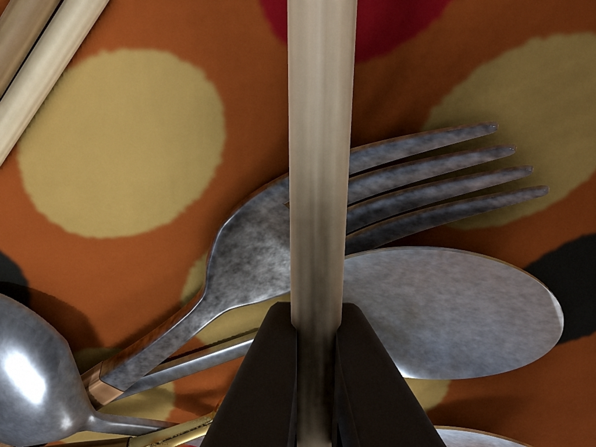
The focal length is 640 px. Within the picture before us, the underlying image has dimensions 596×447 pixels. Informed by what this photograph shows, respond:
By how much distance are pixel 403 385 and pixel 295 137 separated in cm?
2.7

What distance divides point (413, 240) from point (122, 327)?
0.067m

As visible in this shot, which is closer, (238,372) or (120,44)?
(238,372)

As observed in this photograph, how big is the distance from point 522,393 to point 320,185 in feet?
0.381

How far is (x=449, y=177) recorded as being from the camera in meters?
0.118

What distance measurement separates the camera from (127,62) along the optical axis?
104 millimetres

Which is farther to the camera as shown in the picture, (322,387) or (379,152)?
(379,152)

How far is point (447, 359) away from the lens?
0.134 m

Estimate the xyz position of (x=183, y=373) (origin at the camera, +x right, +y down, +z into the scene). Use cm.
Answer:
(-2.6, 3.4, 14.6)

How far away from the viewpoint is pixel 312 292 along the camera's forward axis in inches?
2.79

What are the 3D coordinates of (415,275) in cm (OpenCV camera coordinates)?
(2.2, 1.0, 12.0)

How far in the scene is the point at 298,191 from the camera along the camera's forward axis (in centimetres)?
6.4

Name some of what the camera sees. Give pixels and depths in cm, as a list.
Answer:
- pale chopstick [51,52]: 9.8 cm
- fork [254,238]: 12.2 cm

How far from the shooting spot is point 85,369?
15.0 centimetres

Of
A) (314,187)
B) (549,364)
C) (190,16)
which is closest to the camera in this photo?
(314,187)

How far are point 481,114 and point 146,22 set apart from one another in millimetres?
58

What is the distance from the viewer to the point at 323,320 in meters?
0.073

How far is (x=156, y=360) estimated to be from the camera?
0.136 metres
